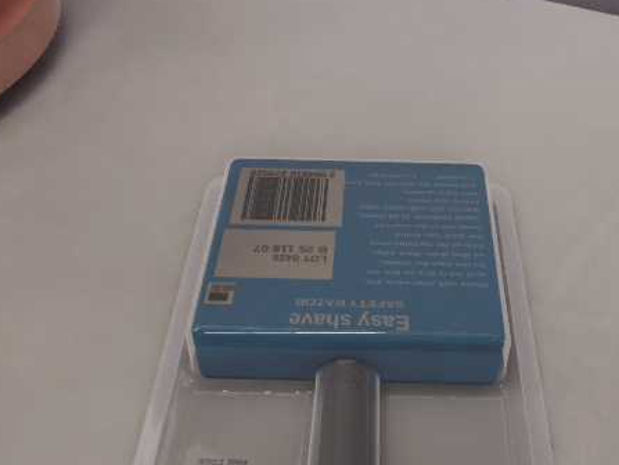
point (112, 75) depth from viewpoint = 13 in.
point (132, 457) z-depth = 8 in.
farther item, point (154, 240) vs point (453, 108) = Point (453, 108).
